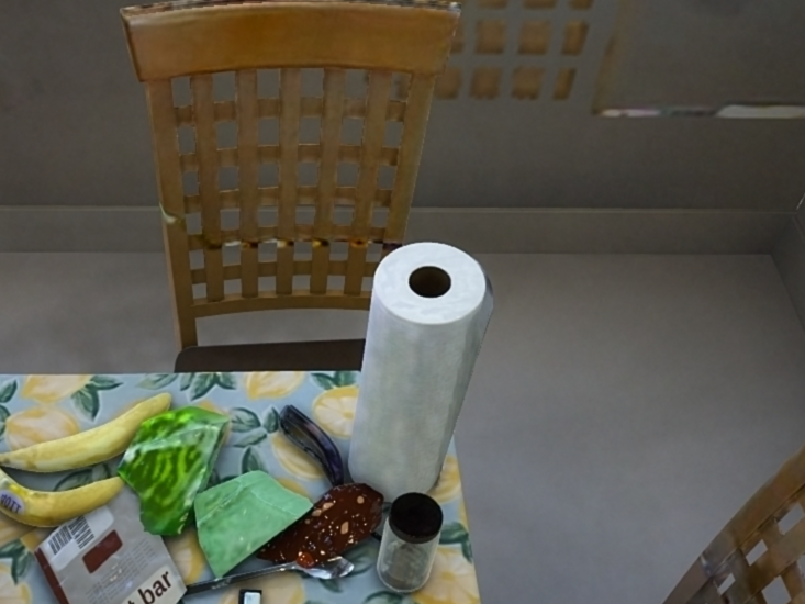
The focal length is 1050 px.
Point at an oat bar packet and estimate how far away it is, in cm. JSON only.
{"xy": [108, 572], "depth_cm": 102.7}
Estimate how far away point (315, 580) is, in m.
1.043
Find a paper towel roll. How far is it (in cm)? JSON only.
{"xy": [417, 299], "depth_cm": 89.6}
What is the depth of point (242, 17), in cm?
131.0
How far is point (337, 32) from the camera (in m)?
1.334
